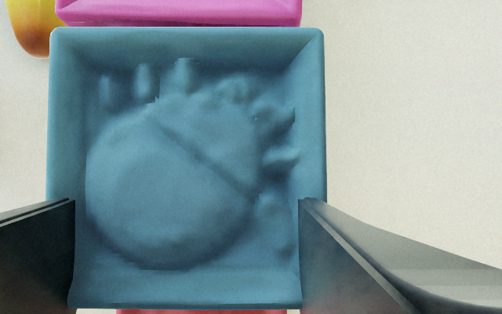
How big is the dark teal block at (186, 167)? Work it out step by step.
True size ≈ 5.5 cm
Endpoints: (186, 26), (186, 310)
Size in the image = 310 − 26 = 284 px
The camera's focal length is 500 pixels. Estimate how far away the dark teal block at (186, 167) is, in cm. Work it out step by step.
Depth = focal length × true size / size in the image = 500 × 5.5 / 284 = 9.7 cm
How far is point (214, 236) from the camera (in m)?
0.10
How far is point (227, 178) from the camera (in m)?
0.10
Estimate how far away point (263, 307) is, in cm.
9.5
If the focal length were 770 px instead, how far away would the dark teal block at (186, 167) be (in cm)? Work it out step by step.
Depth = focal length × true size / size in the image = 770 × 5.5 / 284 = 14.9 cm
